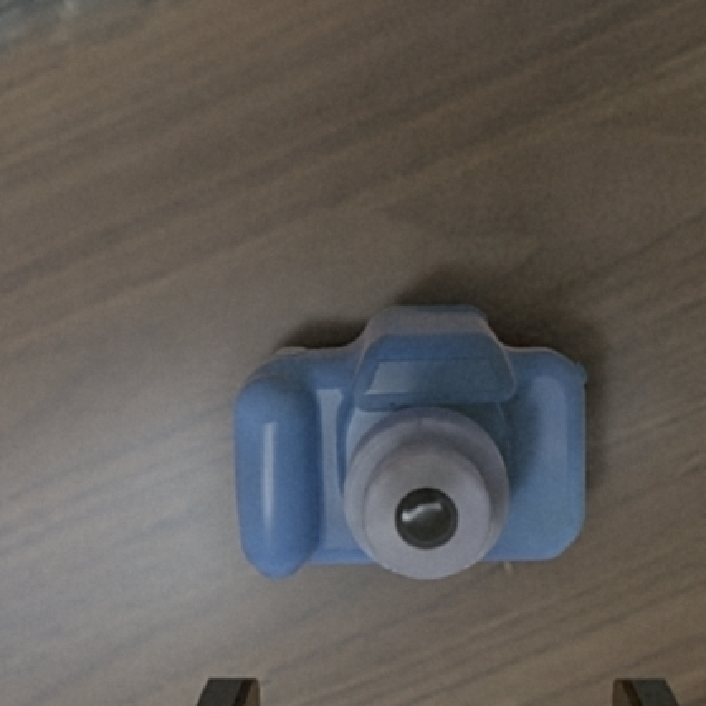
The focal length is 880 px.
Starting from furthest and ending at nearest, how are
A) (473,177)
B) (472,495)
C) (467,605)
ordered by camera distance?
(467,605) > (473,177) > (472,495)

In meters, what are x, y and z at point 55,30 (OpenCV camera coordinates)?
(-0.072, -0.078, 0.214)

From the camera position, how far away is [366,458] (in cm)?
19.0

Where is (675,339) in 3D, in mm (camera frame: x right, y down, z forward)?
(81, -3, 217)

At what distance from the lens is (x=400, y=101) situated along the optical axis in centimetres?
21.1

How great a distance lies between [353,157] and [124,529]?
0.371 feet

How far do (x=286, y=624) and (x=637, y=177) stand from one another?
147 mm

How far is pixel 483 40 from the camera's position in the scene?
206 mm

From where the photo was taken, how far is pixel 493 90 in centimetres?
20.8

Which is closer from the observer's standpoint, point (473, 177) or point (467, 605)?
point (473, 177)

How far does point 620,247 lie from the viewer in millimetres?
213

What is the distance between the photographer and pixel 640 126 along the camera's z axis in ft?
0.68

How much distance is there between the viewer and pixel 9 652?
24.7 cm

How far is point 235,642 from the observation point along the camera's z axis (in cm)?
24.2

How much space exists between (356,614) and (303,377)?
71 millimetres

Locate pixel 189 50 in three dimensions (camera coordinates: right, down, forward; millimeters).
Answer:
(-40, -73, 212)

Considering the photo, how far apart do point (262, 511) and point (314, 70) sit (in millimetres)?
105

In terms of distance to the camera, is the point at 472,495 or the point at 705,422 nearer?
the point at 472,495

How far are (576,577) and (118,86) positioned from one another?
170 millimetres

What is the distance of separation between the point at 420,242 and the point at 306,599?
0.324ft

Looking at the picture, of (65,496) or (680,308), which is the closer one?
(680,308)

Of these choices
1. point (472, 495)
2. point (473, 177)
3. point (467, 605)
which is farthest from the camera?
point (467, 605)

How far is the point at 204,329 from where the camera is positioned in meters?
0.23
